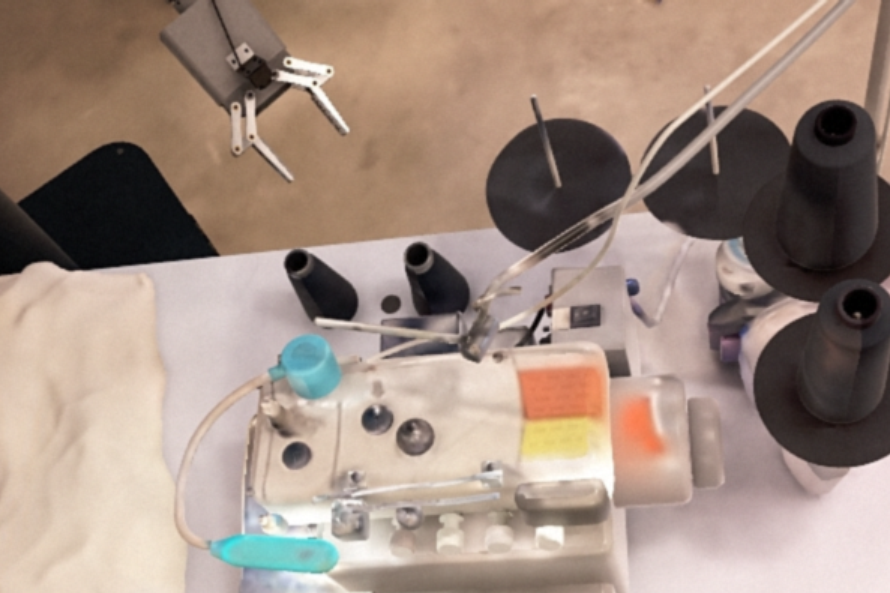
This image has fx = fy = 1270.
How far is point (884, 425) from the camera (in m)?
0.94
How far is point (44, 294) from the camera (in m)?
1.38
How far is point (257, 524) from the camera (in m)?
1.15
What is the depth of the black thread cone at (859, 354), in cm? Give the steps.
True span ≈ 5.6 cm
Opposite edges: (807, 338), (888, 364)
Span in the image = √((888 − 807)² + (364 − 338)²) = 85 px
Distance = focal length × true span / span in the image = 1270 × 5.6 / 85 = 83.7 cm
